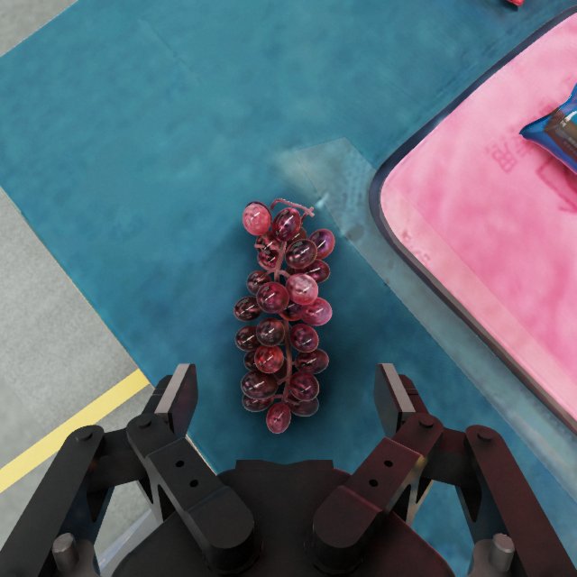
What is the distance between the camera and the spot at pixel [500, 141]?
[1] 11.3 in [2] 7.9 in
[1] 11.3 in
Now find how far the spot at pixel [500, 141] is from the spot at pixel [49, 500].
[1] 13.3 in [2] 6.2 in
[1] 13.3 in
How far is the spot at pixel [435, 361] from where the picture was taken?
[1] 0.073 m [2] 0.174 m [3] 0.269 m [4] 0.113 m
[3] 0.269 m
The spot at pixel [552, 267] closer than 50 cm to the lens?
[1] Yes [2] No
[1] Yes
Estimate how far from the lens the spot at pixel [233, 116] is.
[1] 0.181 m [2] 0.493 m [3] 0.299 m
[3] 0.299 m
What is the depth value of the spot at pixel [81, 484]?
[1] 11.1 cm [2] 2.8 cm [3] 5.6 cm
[1] 11.1 cm
